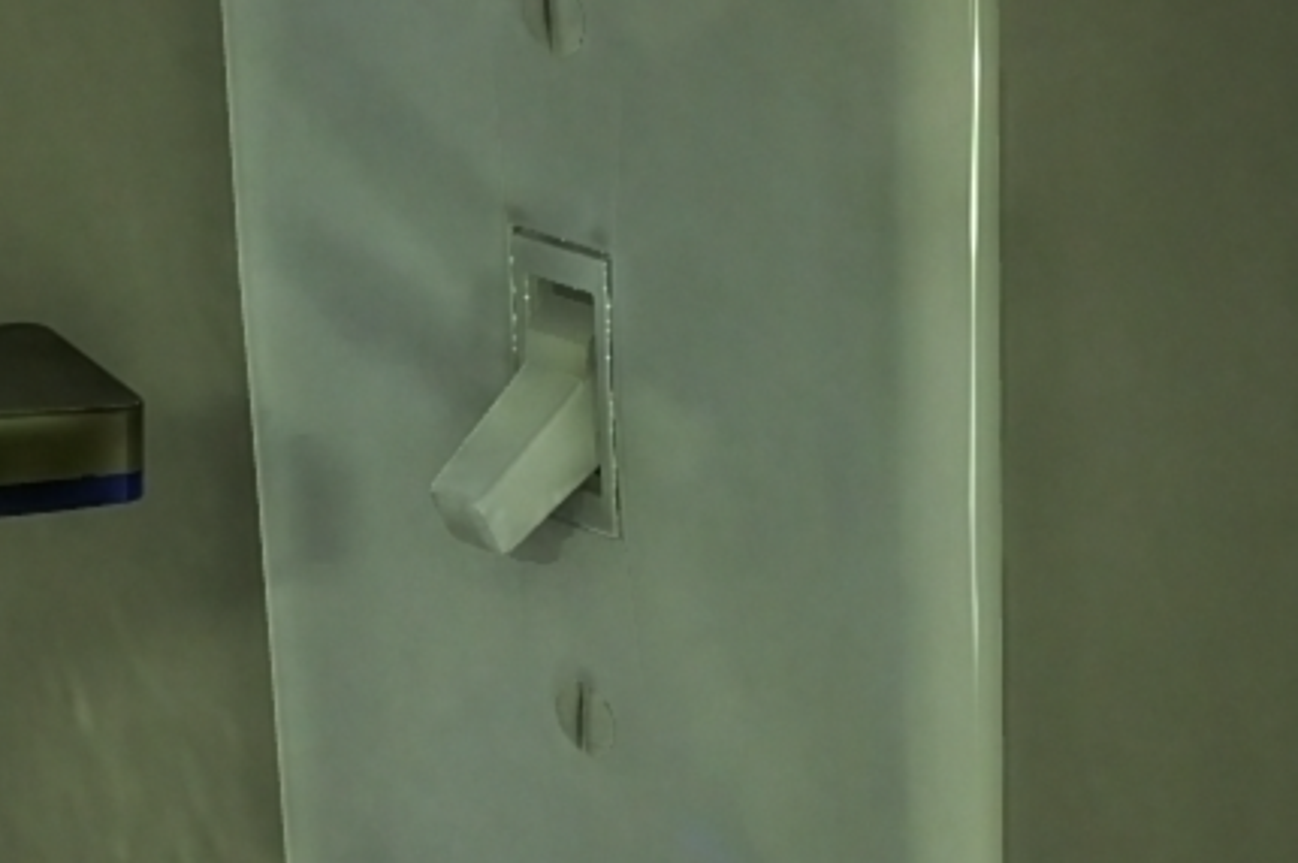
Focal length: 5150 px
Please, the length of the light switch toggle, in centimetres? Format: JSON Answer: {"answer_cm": 1.9}
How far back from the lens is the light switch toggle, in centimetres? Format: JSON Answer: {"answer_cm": 40.3}
